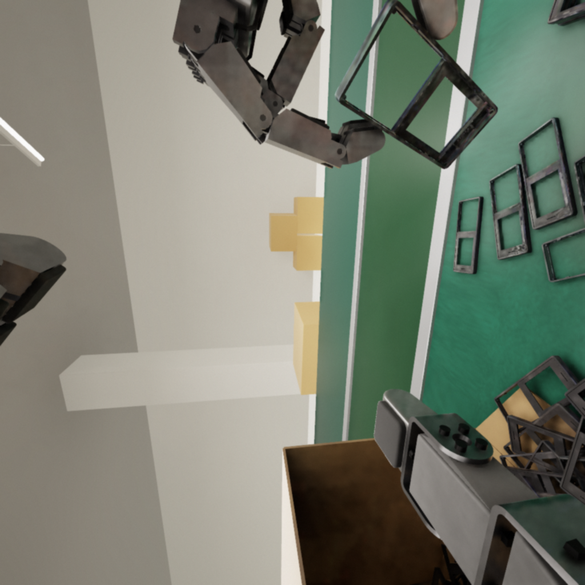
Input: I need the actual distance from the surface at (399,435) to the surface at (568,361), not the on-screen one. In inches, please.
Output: The distance is about 14.7 inches.
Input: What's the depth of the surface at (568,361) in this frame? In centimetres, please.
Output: It's roughly 36.3 centimetres from the lens.
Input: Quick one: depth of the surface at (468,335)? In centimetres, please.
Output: It's about 52.8 centimetres away.
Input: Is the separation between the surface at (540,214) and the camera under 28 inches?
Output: Yes
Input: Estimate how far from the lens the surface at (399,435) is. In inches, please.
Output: I'd say 5.0 inches.
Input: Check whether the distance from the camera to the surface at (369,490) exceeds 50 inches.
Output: No
